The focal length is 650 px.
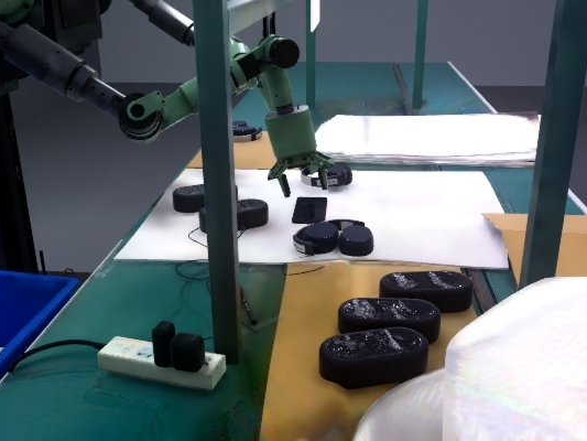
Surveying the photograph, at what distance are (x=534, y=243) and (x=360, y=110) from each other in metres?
1.947

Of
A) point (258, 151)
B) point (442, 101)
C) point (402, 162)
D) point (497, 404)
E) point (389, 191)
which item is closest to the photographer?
point (497, 404)

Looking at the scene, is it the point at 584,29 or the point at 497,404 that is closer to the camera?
the point at 497,404

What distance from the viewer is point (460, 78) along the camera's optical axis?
3.533 metres

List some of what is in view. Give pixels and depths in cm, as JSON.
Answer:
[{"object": "grey-green post", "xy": [216, 43], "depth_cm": 84.4}, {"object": "black headphones", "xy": [323, 233], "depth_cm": 140.0}, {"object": "white power strip", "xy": [124, 363], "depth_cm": 98.0}, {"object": "black rounded case", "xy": [387, 366], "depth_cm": 94.8}, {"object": "black plug adapter", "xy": [181, 354], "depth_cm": 92.6}]

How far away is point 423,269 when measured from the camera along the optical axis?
1.325 metres

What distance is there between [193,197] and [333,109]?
52.46 inches

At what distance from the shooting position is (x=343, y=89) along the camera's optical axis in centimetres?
324.8

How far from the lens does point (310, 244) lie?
53.42 inches

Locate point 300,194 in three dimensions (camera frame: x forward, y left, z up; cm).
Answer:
(175.6, -1.8, 7.0)

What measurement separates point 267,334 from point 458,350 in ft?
1.622

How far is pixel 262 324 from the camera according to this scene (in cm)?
113.6

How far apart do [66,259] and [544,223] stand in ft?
8.699

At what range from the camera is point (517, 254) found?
52.11 inches

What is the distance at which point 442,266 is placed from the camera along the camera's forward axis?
1.339 m

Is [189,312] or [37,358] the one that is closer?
[37,358]

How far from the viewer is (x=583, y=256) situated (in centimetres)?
130.7

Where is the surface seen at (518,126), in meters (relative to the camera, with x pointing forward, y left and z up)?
(2.276, -0.785, 0.329)
